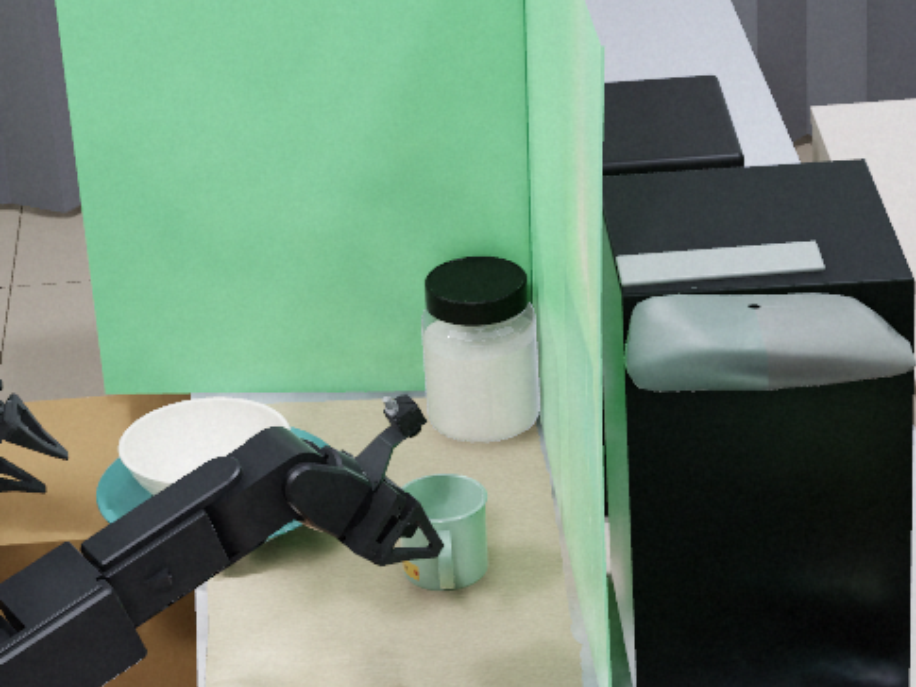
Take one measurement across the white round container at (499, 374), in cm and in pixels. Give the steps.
Physical size ~ 11.6 cm
Edge pixels: (425, 376), (538, 370)
Apparent size = sqrt((538 - 425)**2 + (376 - 370)**2) = 113 px
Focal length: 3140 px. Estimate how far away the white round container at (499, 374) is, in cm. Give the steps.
Distance = focal length * physical size / apparent size = 3140 * 11.6 / 113 = 322.3 cm
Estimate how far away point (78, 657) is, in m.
2.59
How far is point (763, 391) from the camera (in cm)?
265.8
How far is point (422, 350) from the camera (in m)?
3.31
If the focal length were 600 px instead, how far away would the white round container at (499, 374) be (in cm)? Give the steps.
Distance = focal length * physical size / apparent size = 600 * 11.6 / 113 = 61.6 cm
